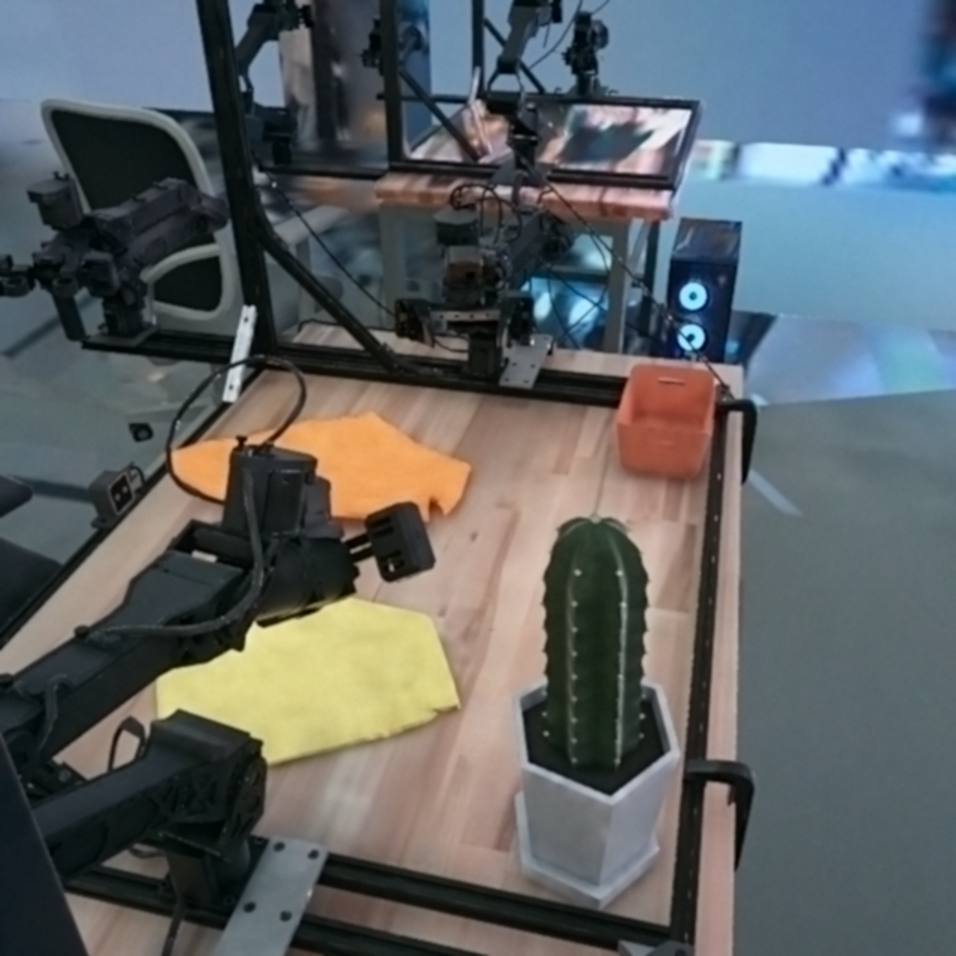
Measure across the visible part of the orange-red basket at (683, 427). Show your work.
Real size ≈ 13.6 cm
Opposite edges: (616, 414), (710, 425)
Size in the image = sqrt((710 - 616)^2 + (425 - 414)^2) = 95 px
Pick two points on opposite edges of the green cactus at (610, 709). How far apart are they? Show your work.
Real size ≈ 12.1 cm
Opposite edges: (513, 713), (667, 708)
Size in the image = sqrt((667 - 513)^2 + (713 - 708)^2) = 154 px
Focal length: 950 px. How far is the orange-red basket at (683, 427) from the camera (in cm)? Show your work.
Distance from the camera = focal length * real size / size in the image = 950 * 13.6 / 95 = 136.0 cm
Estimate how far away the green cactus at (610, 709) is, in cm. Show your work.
Distance from the camera = focal length * real size / size in the image = 950 * 12.1 / 154 = 74.6 cm
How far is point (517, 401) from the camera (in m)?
1.47
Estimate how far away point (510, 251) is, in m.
1.44
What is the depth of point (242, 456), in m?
0.67
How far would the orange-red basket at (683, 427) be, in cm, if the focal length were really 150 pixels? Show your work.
Distance from the camera = focal length * real size / size in the image = 150 * 13.6 / 95 = 21.5 cm
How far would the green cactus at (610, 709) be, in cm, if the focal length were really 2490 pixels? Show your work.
Distance from the camera = focal length * real size / size in the image = 2490 * 12.1 / 154 = 195.6 cm
